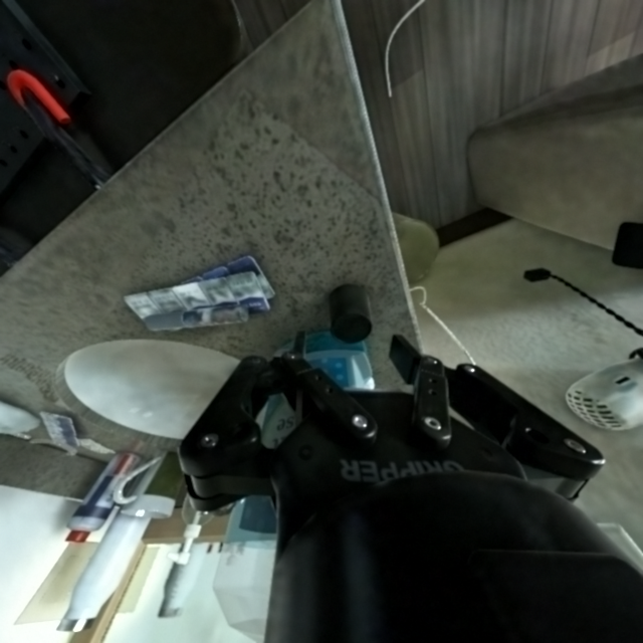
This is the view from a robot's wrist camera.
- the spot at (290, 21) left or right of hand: left
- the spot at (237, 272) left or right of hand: left
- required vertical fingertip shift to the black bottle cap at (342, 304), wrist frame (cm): 2.3 up
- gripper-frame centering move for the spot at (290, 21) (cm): 3.8 left, 18.7 up
